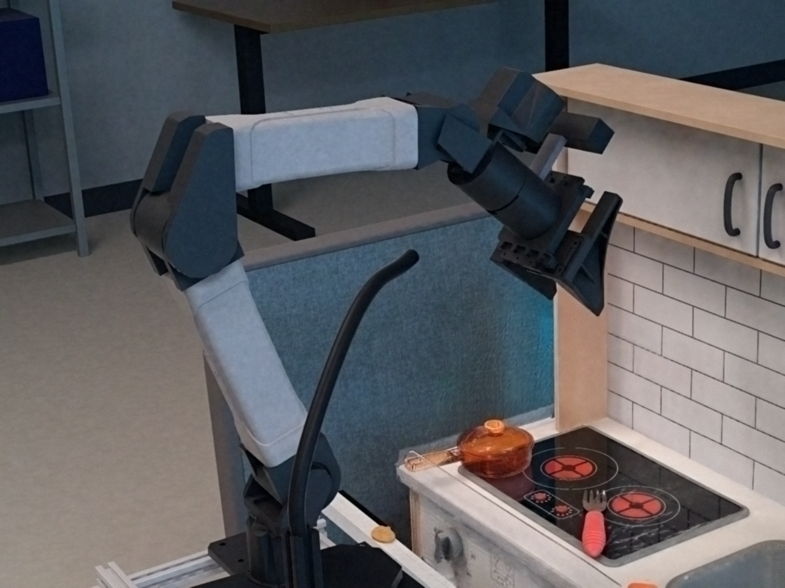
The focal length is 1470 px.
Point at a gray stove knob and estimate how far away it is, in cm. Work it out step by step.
Location: (449, 545)
Endpoints: (448, 526), (448, 563)
Span in the image = 563 - 526 = 37 px
True span ~ 4.1 cm
Distance = focal length * true span / span in the image = 1470 * 4.1 / 37 = 162.9 cm
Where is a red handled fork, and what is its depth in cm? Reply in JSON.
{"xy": [593, 525], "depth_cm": 150.5}
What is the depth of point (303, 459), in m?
1.008
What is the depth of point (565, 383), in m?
1.751
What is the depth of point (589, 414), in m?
1.784
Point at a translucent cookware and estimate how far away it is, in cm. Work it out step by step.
Location: (484, 444)
Endpoints: (459, 438), (531, 438)
Span in the image = 531 - 459 = 72 px
True span ~ 8.2 cm
Distance = focal length * true span / span in the image = 1470 * 8.2 / 72 = 167.4 cm
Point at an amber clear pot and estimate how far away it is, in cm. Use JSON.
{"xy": [518, 466], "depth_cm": 164.8}
